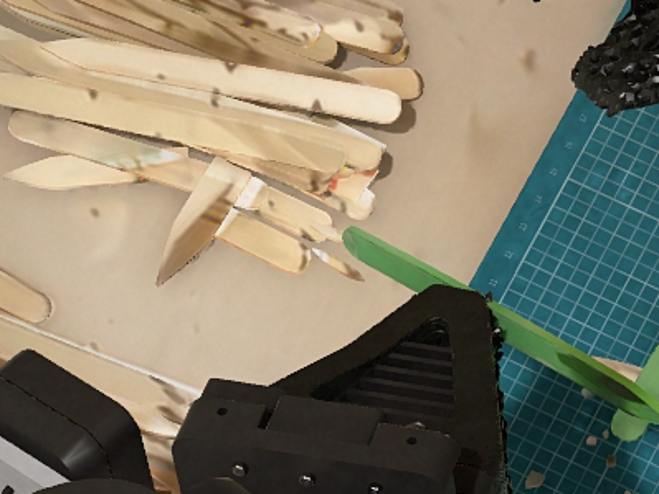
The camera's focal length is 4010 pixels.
Query: Which of these is closer to the viewer: the wooden stick at <207, 213> or the green stick at <578, 362>?
Result: the green stick
Query: What's the depth of the point at <118, 124> in this frame?
Result: 45.7 in
Query: Not the pixel distance, the real one: how far is the green stick at <578, 362> from the point at <568, 134>?
Result: 8.9 in
Query: Distance to the point at <212, 4> exceeds distance to the point at <524, 324> by how much?
Result: 8.2 in
Query: Distance, the wooden stick at <207, 213> to the point at <118, 124>?
Result: 1.4 in
Query: Is it the point at <603, 390> or the point at <568, 134> that's farther from the camera?
Result: the point at <568, 134>
Query: How far is the point at <251, 399> from where the picture was taken?
Result: 35.9 in
Query: Depth of the point at <185, 475> from the viewer?
Result: 35.6 in
